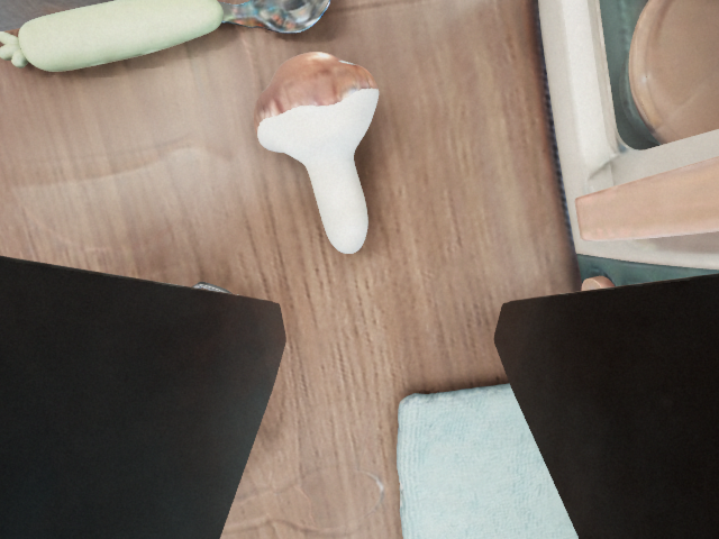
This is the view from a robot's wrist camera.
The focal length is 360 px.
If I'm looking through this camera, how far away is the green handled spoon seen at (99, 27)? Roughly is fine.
6 inches

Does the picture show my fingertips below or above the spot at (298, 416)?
above

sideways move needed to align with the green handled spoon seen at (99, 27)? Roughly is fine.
left: 5 inches

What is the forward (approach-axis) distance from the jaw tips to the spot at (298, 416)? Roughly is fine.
2 inches

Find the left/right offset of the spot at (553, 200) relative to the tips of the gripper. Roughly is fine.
right: 4 inches

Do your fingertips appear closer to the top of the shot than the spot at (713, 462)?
yes

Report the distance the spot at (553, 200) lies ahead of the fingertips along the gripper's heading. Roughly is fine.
4 inches

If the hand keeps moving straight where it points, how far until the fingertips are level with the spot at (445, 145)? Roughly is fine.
5 inches

